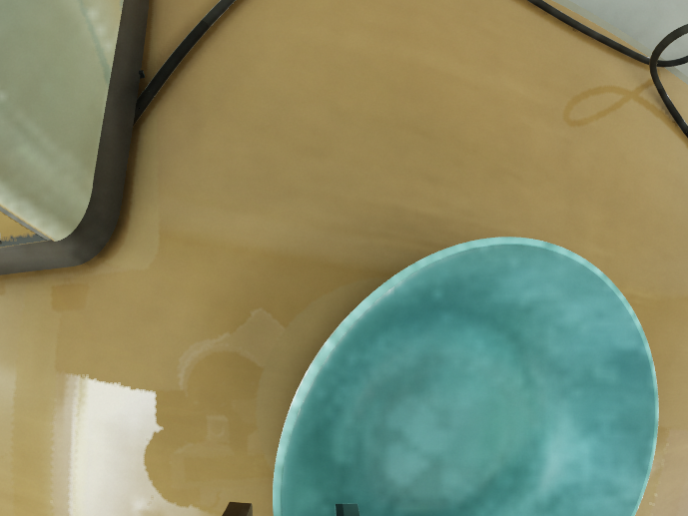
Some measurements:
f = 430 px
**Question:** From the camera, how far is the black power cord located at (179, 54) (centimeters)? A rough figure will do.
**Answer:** 19 centimetres

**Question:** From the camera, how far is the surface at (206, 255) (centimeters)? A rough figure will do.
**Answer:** 19 centimetres

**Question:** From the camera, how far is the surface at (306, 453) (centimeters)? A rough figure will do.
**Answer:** 16 centimetres

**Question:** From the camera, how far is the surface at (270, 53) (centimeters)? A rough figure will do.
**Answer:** 21 centimetres

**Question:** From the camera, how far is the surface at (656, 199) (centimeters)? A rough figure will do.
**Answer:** 27 centimetres

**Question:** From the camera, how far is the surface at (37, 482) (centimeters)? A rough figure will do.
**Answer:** 15 centimetres

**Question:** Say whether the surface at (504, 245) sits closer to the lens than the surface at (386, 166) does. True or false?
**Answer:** True

